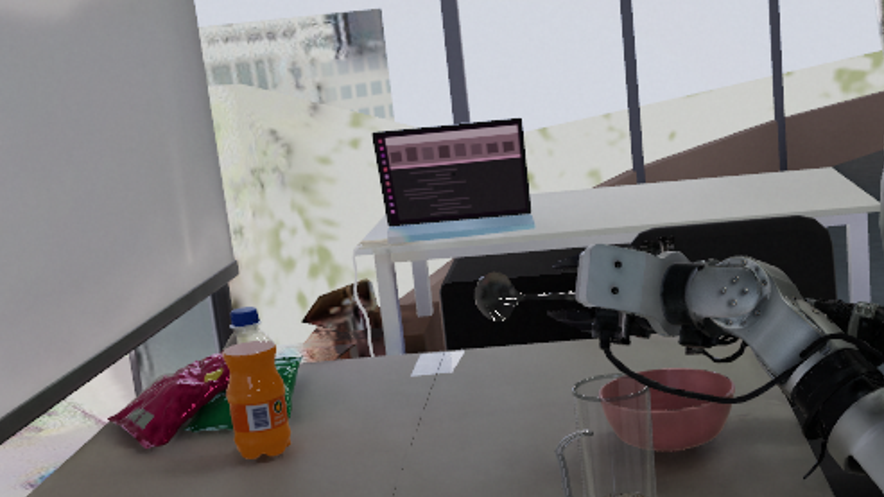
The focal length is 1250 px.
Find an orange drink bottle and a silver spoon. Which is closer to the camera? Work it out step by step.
Orange drink bottle: pixel (260, 415), depth: about 130.0 cm
Silver spoon: pixel (497, 304), depth: about 108.6 cm
Comparison: 108.6 < 130.0
Closer: silver spoon
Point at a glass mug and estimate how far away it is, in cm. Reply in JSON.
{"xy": [614, 467], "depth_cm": 101.8}
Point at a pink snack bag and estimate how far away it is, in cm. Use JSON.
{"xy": [210, 375], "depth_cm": 148.8}
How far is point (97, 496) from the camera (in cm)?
125.9
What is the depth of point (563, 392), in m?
1.438
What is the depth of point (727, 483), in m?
1.132
